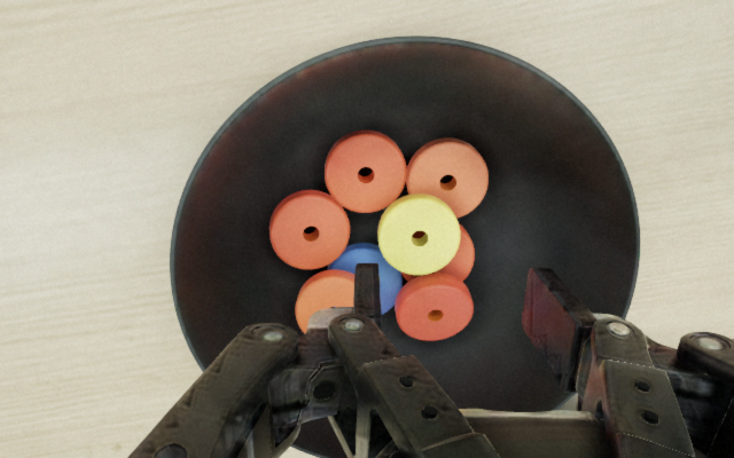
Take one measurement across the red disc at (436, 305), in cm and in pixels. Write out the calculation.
True size ≈ 3.6 cm
Edges: (395, 316), (471, 297)
Size in pixels = √((471 - 395)² + (316 - 297)²) = 78 px
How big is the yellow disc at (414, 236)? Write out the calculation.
True size ≈ 3.6 cm
Edges: (382, 252), (455, 216)
Size in pixels = √((455 - 382)² + (252 - 216)²) = 81 px
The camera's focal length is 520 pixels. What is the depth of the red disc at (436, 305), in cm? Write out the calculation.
Depth = focal length · true size / size in pixels = 520 · 3.6 / 78 = 24.0 cm
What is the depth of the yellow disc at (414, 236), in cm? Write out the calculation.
Depth = focal length · true size / size in pixels = 520 · 3.6 / 81 = 23.1 cm
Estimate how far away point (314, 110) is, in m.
0.22
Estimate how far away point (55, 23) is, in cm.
21.7
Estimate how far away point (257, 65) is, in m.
0.23
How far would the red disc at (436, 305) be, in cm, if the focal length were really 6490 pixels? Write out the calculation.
Depth = focal length · true size / size in pixels = 6490 · 3.6 / 78 = 299.5 cm
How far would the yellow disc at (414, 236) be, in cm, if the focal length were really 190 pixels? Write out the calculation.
Depth = focal length · true size / size in pixels = 190 · 3.6 / 81 = 8.4 cm
